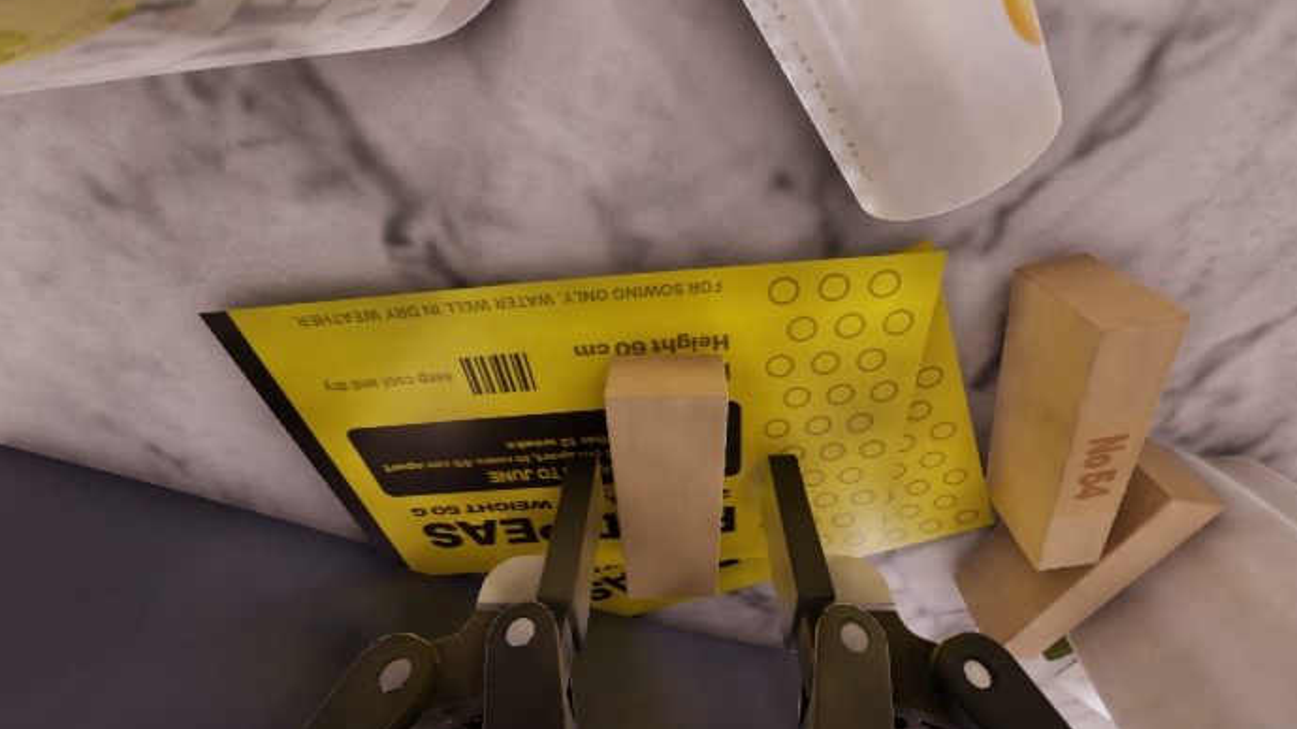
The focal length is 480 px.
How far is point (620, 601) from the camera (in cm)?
17.3
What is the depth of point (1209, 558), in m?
0.113
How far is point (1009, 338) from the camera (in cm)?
11.1
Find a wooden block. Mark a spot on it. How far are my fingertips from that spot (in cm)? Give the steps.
Where the fingertips would meet: at (684, 476), depth ≈ 13.0 cm
Wooden block: at (656, 522), depth ≈ 11.9 cm
Ahead = object depth - fingertip depth = 11.9 - 13.0 = -1.1 cm
Right of the fingertips ≈ -0.7 cm
Down from the fingertips ≈ 0.9 cm
Distance = √(ahead² + right² + down²) = √((-1.1)² + (-0.7)² + 0.9²) = 1.6 cm
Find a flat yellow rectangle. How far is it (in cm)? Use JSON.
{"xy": [919, 511], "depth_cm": 14.5}
